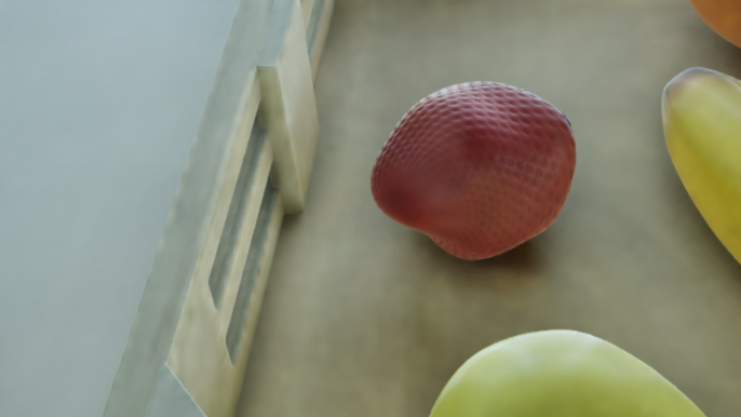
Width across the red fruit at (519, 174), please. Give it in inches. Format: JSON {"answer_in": 1.7}
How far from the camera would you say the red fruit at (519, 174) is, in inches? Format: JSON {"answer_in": 9.6}
